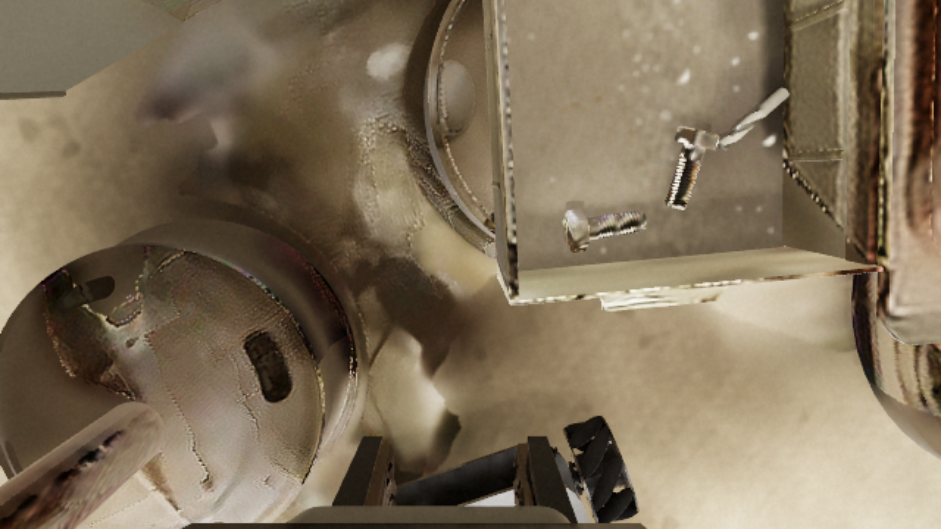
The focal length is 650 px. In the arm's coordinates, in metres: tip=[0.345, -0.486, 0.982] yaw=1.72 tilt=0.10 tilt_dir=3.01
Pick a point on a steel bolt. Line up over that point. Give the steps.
Steel bolt: pixel (596, 228)
Spot straight below the gripper: (453, 213)
Error right in the image ≈ 0.059 m
Error up in the image ≈ 0.045 m (as if seen from straight overhead; perspective puts the point's pixel below the landing spot)
Image right, in the arm's axes = (cos(yaw), sin(yaw)) = (cos(1.72), sin(1.72)) = (-0.149, 0.989)
Image up, in the arm's axes = (-sin(yaw), cos(yaw)) = (-0.989, -0.149)
Move = error right * image right + error up * image up = 0.059 * (-0.149, 0.989) + 0.045 * (-0.989, -0.149) = (-0.053, 0.052) m
Goal = tip + move = (0.345, -0.486) + (-0.053, 0.052) = (0.292, -0.434) m
Length of the move = sqrt((-0.053)^2 + 0.052^2) = 0.074 m
Lined up before moving (within 0.02 m)? 0.074 >= 0.02, so no
